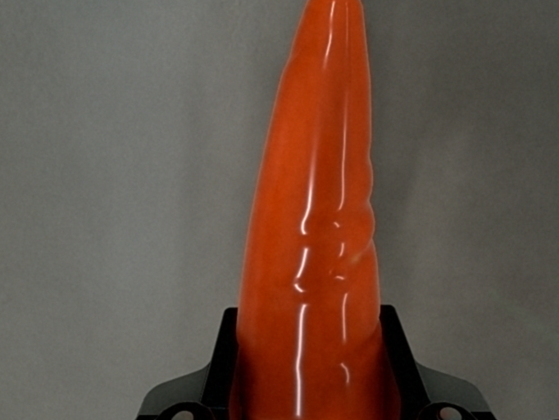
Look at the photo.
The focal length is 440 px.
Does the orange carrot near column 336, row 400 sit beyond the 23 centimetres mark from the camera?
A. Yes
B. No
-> B
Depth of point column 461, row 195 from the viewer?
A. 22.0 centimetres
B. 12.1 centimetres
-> A
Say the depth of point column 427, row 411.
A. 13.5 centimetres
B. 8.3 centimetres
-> B
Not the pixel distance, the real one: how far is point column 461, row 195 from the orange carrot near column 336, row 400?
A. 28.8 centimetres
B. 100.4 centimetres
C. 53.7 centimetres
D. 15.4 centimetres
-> D
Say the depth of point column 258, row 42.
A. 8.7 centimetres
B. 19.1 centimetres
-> B
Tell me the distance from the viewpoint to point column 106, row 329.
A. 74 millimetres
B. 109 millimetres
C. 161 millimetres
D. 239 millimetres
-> D
